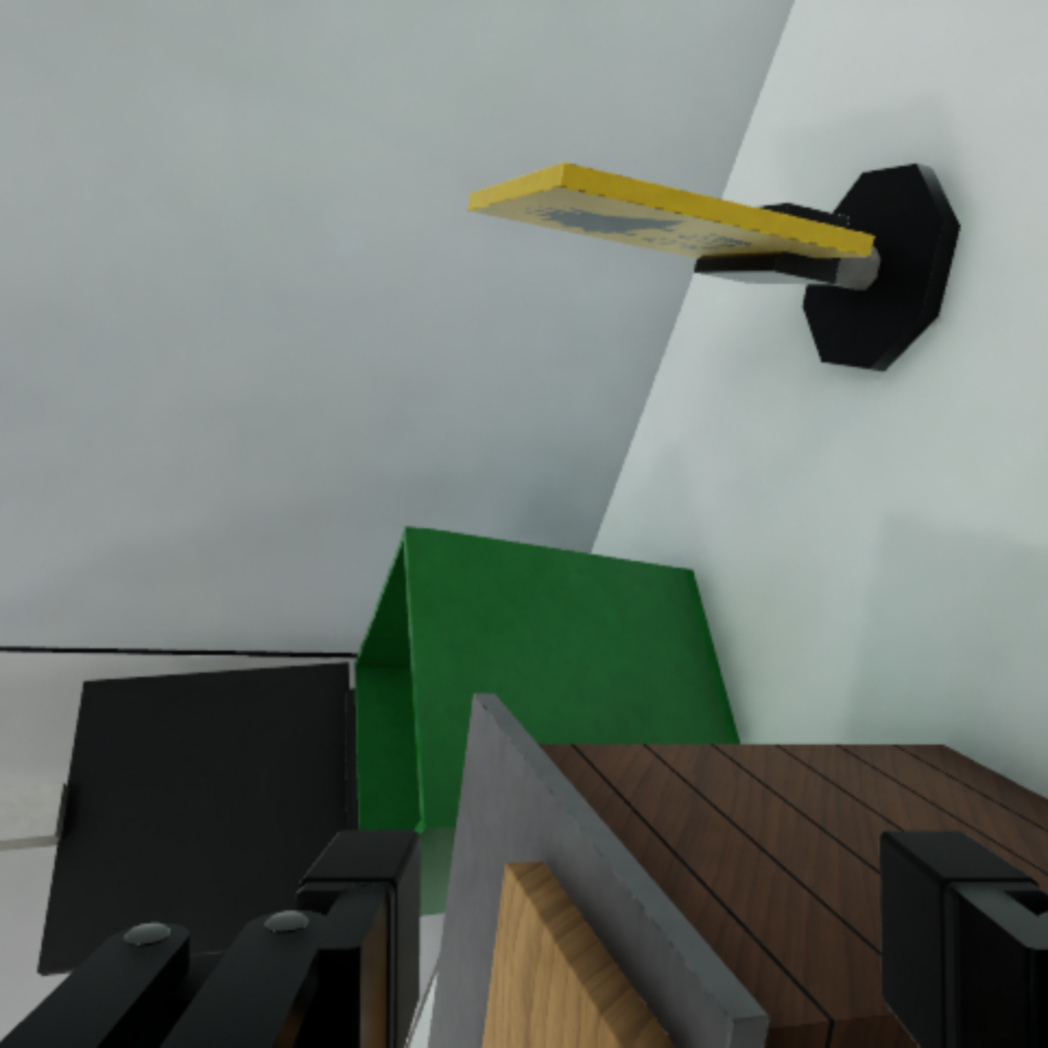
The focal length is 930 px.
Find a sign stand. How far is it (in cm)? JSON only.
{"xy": [900, 284], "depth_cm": 25.5}
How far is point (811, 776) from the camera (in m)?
0.199
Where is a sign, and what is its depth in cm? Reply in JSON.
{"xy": [564, 206], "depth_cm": 22.4}
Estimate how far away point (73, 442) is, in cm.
35.7
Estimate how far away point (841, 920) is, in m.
0.140
